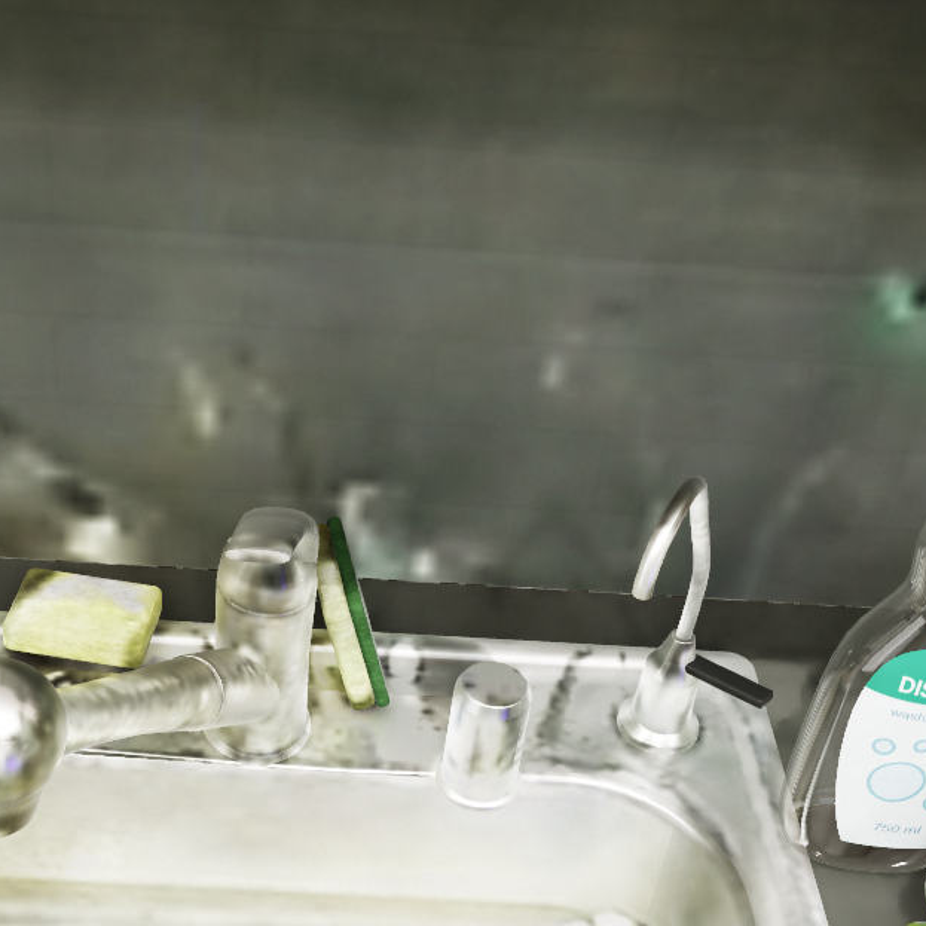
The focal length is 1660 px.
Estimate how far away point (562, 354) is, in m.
0.863
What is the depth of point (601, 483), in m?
0.912
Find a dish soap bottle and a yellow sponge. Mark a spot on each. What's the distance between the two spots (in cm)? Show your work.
Dish soap bottle: pixel (877, 730), depth ~ 74.0 cm
Yellow sponge: pixel (88, 611), depth ~ 88.2 cm
Offset in the image plane ~ 37.4 cm
Depth offset = 88.2 - 74.0 = 14.2 cm
Total distance = sqrt(offset in the image plane**2 + depth offset**2) = sqrt(37.4**2 + 14.2**2) = 40.0 cm
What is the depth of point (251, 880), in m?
0.878
